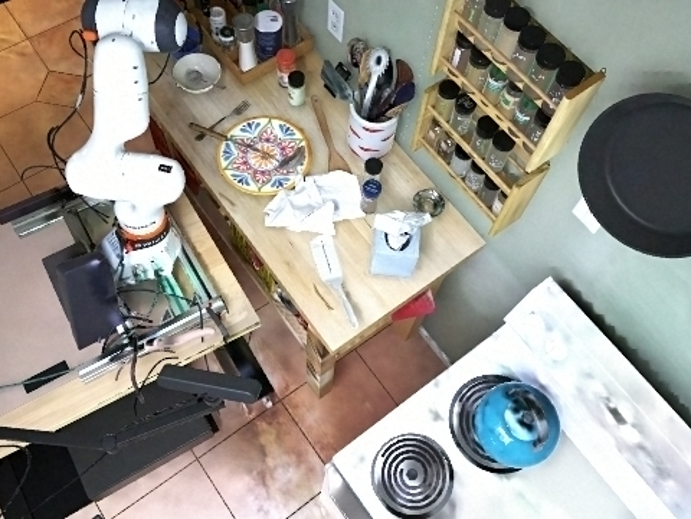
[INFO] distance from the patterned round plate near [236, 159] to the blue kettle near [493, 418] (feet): 3.3
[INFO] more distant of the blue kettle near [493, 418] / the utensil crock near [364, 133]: utensil crock
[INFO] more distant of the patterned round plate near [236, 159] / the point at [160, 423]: patterned round plate near [236, 159]
